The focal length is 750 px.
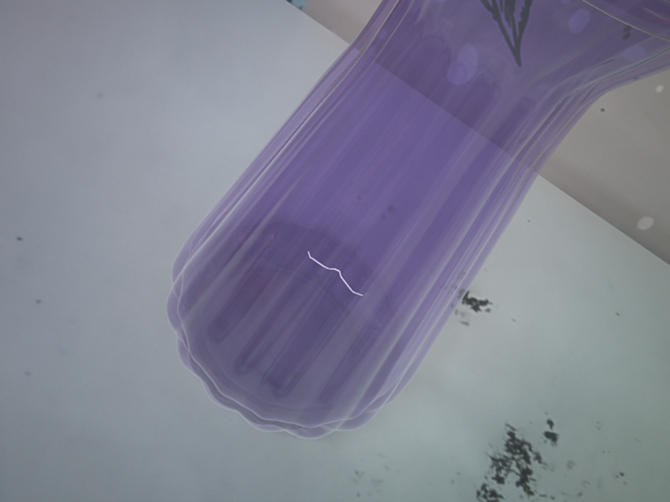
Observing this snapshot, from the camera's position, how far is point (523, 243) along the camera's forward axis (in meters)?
0.44

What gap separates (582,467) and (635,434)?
0.05m

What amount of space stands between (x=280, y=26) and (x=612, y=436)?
0.30 meters

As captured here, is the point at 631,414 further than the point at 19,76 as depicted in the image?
Yes

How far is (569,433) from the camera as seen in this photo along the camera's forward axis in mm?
368

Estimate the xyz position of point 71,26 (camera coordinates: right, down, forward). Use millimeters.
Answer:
(-137, -117, 388)

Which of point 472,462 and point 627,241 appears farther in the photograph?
point 627,241

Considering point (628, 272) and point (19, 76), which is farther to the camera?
point (628, 272)

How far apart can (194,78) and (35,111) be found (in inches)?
3.55

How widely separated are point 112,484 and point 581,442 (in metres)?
0.23

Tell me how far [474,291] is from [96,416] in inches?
8.17

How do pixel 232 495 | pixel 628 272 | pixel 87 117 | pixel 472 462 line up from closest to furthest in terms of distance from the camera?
pixel 232 495, pixel 472 462, pixel 87 117, pixel 628 272

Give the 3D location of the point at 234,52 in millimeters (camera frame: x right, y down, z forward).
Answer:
(-58, -115, 431)

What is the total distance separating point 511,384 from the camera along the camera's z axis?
371 mm

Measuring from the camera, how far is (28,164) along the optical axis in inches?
12.89

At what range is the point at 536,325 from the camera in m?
0.40

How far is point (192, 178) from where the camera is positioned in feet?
1.19

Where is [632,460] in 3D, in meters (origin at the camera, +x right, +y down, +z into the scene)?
(0.149, 0.105, 0.375)

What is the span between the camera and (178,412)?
0.949 feet

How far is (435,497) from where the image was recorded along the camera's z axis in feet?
1.03

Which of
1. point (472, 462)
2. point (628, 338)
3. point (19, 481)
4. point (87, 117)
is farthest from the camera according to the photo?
point (628, 338)

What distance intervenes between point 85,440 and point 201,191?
136mm

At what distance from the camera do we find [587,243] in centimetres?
46.6
